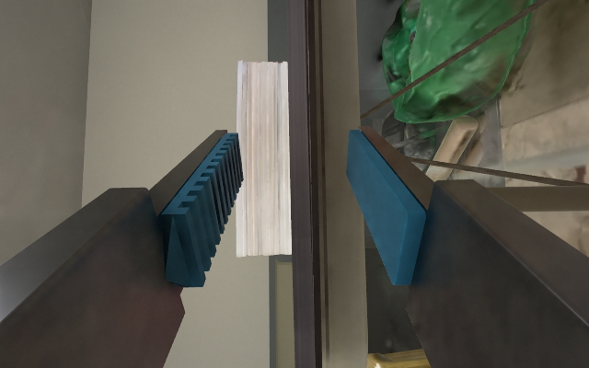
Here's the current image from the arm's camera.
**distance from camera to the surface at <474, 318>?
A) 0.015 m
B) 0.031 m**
B

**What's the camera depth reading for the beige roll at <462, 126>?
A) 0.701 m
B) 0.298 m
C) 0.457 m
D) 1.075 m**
D

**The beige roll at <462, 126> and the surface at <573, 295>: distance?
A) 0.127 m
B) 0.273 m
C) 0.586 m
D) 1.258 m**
D

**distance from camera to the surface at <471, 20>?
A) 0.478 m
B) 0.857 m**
B

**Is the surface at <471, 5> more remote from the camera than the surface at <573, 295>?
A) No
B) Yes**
B

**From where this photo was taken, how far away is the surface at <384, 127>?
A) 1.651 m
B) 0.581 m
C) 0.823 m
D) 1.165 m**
A

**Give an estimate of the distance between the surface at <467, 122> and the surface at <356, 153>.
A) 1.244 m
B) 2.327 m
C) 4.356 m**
A

